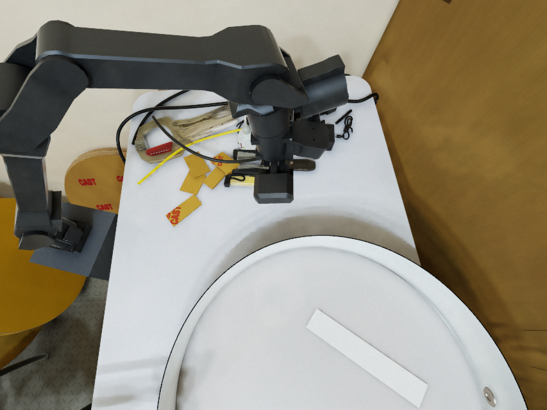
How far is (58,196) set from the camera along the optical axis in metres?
0.43

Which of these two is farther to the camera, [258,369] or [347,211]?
[347,211]

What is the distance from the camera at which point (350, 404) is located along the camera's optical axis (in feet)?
1.49

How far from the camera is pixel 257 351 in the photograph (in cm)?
47.6

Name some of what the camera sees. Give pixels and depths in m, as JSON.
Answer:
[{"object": "yellow utility knife", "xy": [231, 180], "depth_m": 0.588}, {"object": "white strip", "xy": [376, 367], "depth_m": 0.472}, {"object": "flat rectangular block", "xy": [187, 207], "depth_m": 0.572}, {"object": "long black cable", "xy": [124, 123], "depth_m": 0.652}]

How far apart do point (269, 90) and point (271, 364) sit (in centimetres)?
43.9

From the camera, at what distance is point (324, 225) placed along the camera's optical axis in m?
0.57

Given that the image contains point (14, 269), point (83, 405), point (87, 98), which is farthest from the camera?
point (83, 405)

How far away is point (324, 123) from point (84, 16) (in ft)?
1.86

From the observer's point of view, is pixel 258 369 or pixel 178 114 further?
pixel 178 114

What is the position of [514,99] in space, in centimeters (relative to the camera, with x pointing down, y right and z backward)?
(-14.7, 33.2, -40.4)

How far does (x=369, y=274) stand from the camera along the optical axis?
53.2 centimetres

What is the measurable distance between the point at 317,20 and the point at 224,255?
0.56m

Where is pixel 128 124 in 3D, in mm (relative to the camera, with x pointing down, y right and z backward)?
(-269, -486, -864)

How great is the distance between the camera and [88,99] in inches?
29.45

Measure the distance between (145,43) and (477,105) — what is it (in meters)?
0.49

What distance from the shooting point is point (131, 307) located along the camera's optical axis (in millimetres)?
498

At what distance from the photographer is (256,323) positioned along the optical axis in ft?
1.62
